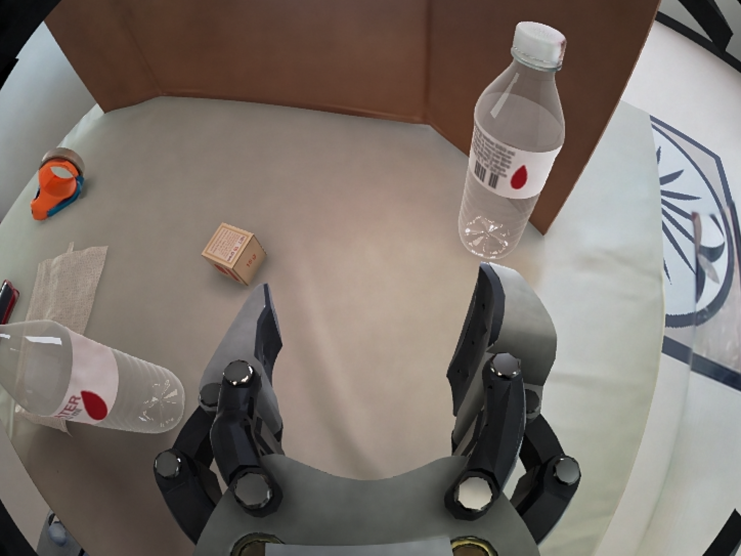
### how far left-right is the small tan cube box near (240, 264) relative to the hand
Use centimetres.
Left: 13.1 cm.

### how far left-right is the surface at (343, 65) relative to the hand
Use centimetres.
Left: 3.8 cm.

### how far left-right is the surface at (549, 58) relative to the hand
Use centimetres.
Right: 10.2 cm.

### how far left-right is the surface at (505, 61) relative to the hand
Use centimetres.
Right: 12.1 cm.

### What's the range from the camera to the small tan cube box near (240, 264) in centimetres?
~31.8 cm.

